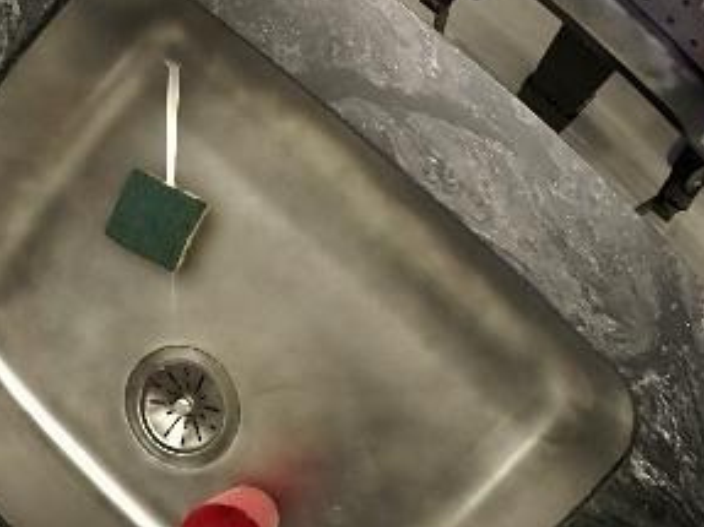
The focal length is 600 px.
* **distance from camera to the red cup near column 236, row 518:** 51 centimetres
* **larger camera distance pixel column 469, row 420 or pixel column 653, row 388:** pixel column 469, row 420
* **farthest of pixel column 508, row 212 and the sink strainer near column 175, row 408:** the sink strainer near column 175, row 408
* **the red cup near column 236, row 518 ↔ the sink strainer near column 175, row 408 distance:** 12 centimetres
